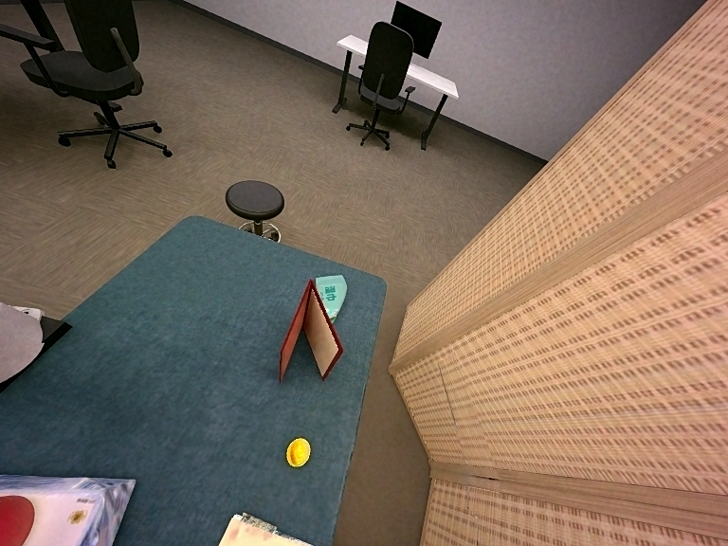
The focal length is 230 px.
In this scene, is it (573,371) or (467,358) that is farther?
(467,358)

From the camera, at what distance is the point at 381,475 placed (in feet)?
3.683

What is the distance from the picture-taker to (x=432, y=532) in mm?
980

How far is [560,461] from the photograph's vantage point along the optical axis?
0.640 m

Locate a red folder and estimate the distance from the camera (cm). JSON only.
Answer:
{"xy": [314, 320], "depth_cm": 52.6}

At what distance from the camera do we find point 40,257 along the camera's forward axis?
4.044 feet

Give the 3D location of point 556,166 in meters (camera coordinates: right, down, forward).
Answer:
(0.635, -0.351, 0.770)

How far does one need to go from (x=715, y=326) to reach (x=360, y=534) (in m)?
1.321

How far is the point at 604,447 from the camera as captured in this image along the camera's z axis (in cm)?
54.9

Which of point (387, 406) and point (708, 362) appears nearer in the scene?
point (708, 362)

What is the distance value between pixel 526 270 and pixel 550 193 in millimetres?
279

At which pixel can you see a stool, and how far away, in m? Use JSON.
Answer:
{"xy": [246, 203], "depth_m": 1.235}

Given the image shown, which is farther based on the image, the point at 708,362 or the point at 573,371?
the point at 573,371

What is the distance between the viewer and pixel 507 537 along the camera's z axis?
70.9cm

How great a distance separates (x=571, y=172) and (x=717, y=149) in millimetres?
336

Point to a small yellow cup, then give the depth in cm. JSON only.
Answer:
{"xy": [301, 454], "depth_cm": 50.3}

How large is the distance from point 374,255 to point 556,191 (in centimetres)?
134.6

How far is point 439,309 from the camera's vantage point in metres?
1.130

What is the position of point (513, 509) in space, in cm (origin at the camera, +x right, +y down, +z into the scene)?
(47.2, 74.7, 73.8)

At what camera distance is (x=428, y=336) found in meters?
1.089
